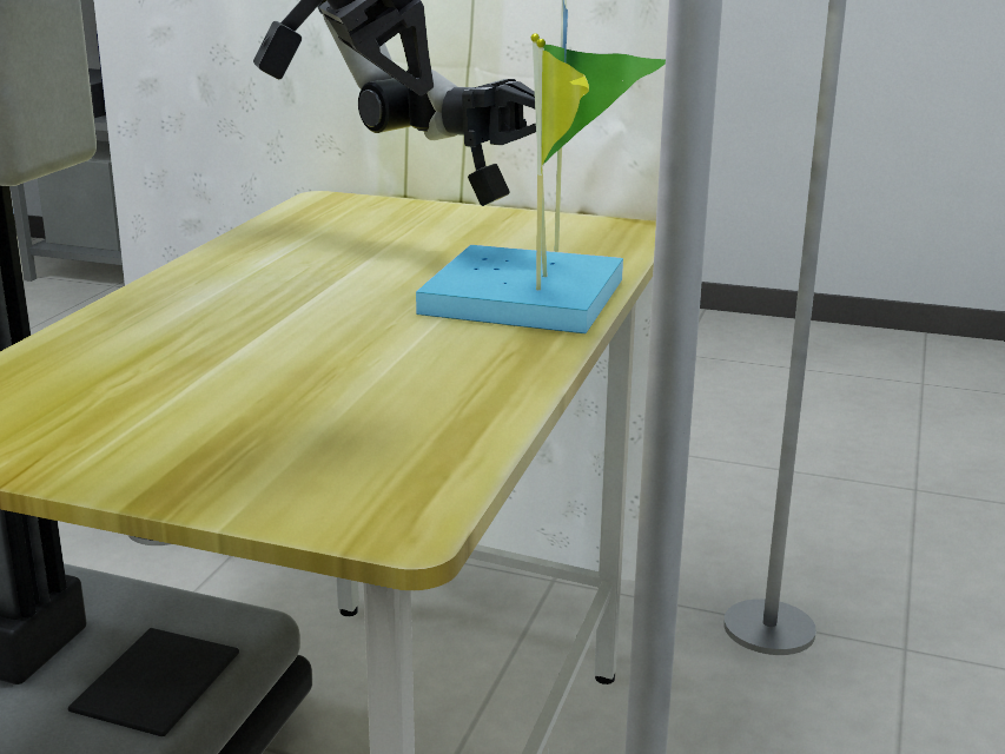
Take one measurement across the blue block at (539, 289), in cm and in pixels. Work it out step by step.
Physical size ≈ 21.0 cm
Opposite edges: (429, 280), (611, 296)
Size in pixels = sqrt((611 - 429)^2 + (296 - 280)^2) = 183 px
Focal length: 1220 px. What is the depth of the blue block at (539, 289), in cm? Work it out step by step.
Distance = focal length * physical size / size in pixels = 1220 * 21.0 / 183 = 140.0 cm
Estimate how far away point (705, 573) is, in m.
2.25
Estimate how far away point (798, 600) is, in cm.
216.2
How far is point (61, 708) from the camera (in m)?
1.62
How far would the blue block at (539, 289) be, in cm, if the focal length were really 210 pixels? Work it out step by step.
Distance = focal length * physical size / size in pixels = 210 * 21.0 / 183 = 24.1 cm
